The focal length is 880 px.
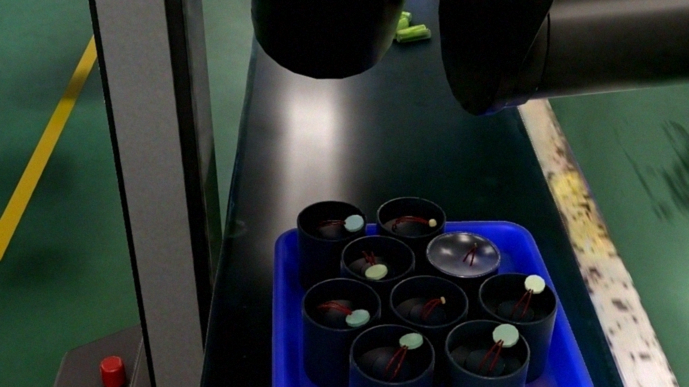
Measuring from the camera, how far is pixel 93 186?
2.323m

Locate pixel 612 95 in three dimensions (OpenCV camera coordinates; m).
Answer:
(0.351, -0.129, 1.155)

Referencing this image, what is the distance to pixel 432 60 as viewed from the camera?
4.026 ft

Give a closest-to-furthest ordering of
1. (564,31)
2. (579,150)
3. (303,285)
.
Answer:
(564,31)
(303,285)
(579,150)

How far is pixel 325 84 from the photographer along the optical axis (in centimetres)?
116.4

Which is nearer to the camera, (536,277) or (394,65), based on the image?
(536,277)

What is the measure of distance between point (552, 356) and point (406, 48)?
0.630 m

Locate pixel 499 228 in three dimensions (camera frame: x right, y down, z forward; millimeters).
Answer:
(152, 34, 862)

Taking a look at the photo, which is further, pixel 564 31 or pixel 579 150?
pixel 579 150

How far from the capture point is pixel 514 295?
739 mm

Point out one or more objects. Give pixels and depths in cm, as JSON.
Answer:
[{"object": "green battery", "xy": [426, 33], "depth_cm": 127.7}]

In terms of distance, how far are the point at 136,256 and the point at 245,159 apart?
0.186m

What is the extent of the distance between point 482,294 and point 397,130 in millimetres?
384

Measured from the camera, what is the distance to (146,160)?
0.983 meters

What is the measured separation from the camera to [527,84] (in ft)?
1.327

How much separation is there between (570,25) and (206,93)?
70.8 centimetres

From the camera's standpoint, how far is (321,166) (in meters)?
0.997

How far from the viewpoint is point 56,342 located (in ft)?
6.035
